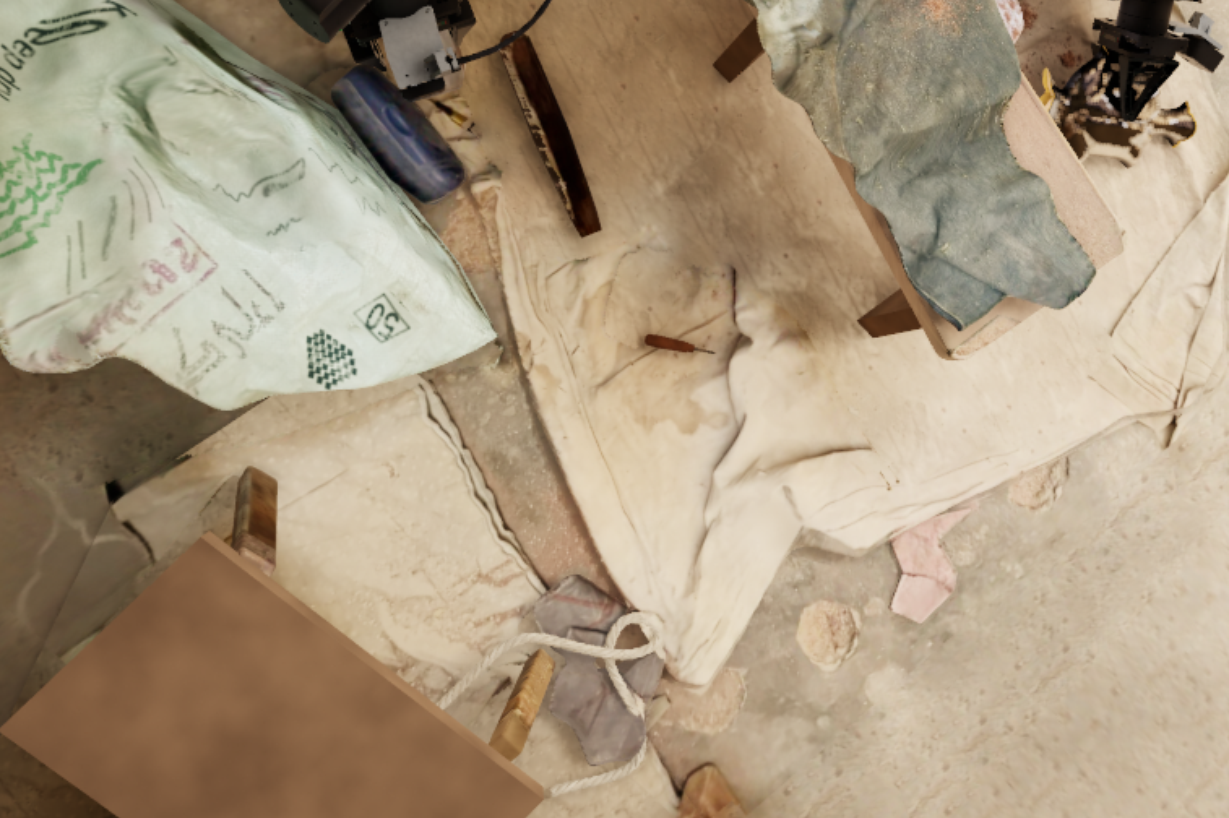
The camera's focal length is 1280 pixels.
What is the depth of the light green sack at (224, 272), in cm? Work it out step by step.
True span ≈ 38.1 cm
Edge pixels: (224, 37), (224, 410)
Apparent span = 410 − 37 = 373 px
Distance = focal length × true span / apparent span = 1280 × 38.1 / 373 = 130.7 cm
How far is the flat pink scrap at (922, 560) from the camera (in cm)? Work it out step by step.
True span ≈ 11.9 cm
Edge pixels: (910, 619), (931, 517)
Apparent span = √((931 − 910)² + (619 − 517)²) = 104 px
Distance = focal length × true span / apparent span = 1280 × 11.9 / 104 = 146.5 cm
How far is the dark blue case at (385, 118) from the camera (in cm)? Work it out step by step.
True span ≈ 16.0 cm
Edge pixels: (348, 71), (446, 196)
Apparent span = √((446 − 348)² + (196 − 71)²) = 159 px
Distance = focal length × true span / apparent span = 1280 × 16.0 / 159 = 128.8 cm
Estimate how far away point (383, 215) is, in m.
1.275
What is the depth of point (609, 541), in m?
1.400
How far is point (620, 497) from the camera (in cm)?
140.3
